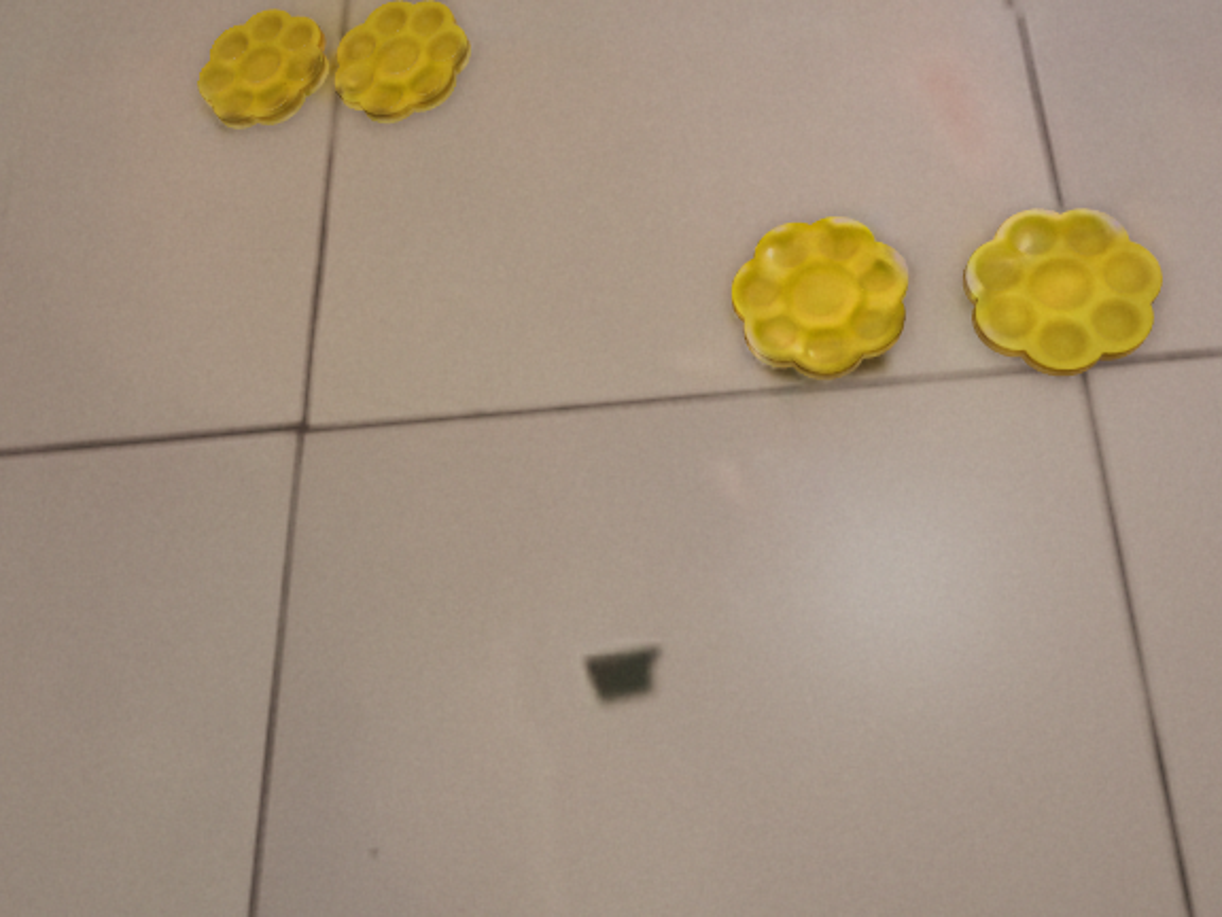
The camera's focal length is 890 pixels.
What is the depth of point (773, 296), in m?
0.475
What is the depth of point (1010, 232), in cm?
45.7
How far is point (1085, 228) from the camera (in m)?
0.454
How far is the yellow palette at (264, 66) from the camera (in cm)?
59.6
